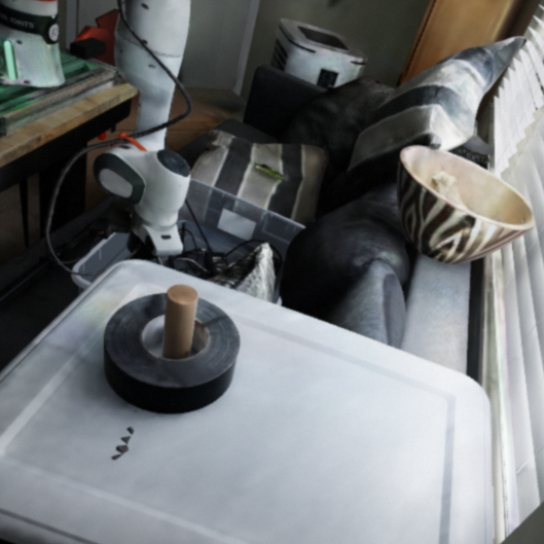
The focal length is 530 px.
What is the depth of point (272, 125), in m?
2.289
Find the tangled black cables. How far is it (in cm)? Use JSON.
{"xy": [218, 258], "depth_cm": 140.2}
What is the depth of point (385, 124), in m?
1.359
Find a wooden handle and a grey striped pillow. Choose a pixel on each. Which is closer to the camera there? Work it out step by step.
Wooden handle: at (173, 346), depth ≈ 61.1 cm
Grey striped pillow: at (458, 78), depth ≈ 126.6 cm
Comparison: 61.1 < 126.6
Closer to the camera: wooden handle
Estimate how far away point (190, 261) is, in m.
1.394
